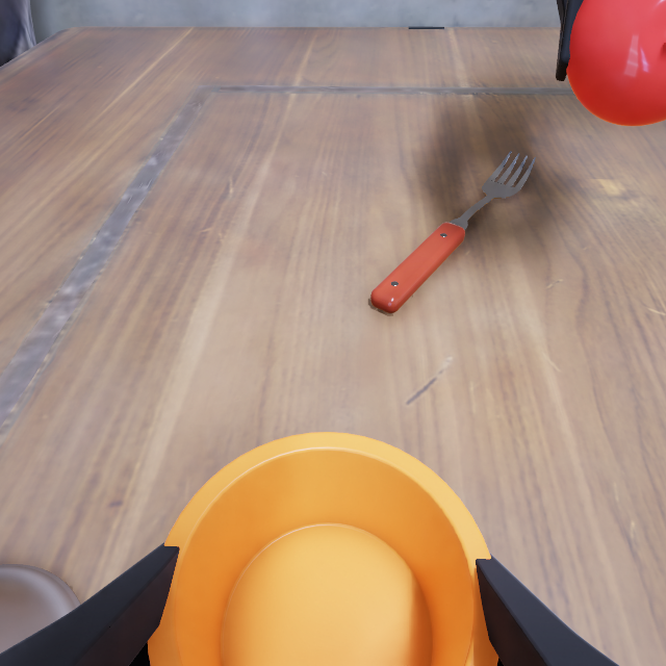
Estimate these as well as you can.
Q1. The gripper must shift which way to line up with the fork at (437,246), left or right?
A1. right

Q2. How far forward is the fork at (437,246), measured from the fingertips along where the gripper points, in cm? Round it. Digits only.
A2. 22

